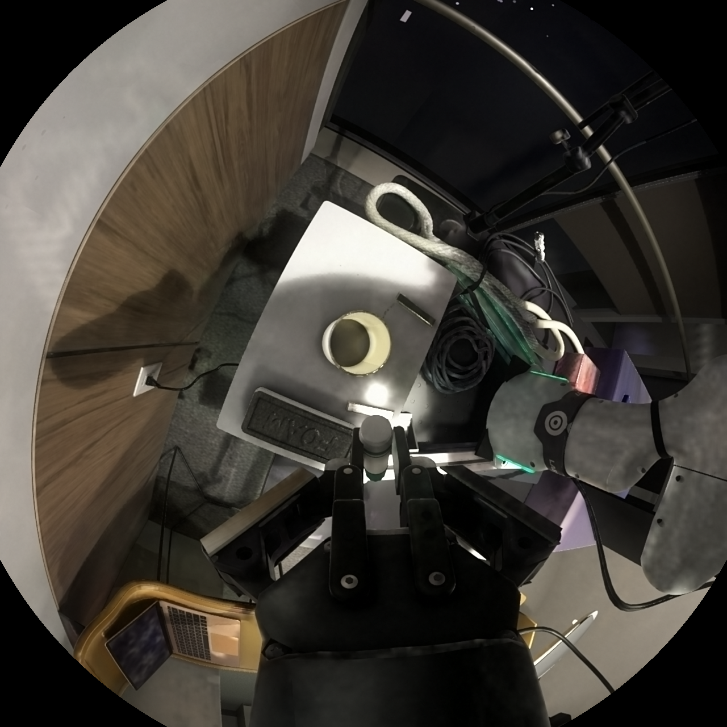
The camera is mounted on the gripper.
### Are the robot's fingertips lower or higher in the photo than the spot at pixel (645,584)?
higher

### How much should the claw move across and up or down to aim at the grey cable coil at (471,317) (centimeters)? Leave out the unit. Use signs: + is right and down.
(15.8, -3.5)

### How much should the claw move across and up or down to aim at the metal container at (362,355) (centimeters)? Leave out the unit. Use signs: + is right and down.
(-1.0, -0.4)

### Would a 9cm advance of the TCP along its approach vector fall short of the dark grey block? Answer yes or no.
yes

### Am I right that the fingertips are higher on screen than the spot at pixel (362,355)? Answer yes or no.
no

